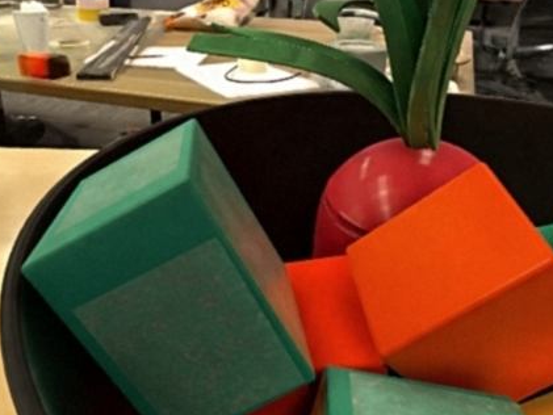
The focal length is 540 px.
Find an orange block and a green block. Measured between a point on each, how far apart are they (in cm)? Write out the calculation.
Orange block: pixel (456, 272), depth: about 9.1 cm
Green block: pixel (222, 304), depth: about 7.9 cm
Offset across the image: about 3.8 cm
Depth offset = 9.1 - 7.9 = 1.2 cm
Distance = sqrt(offset across the image^2 + depth offset^2) = sqrt(3.8^2 + 1.2^2) = 4.0 cm
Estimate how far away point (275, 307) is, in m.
0.083
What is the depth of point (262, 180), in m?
0.168
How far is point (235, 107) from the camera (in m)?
0.159
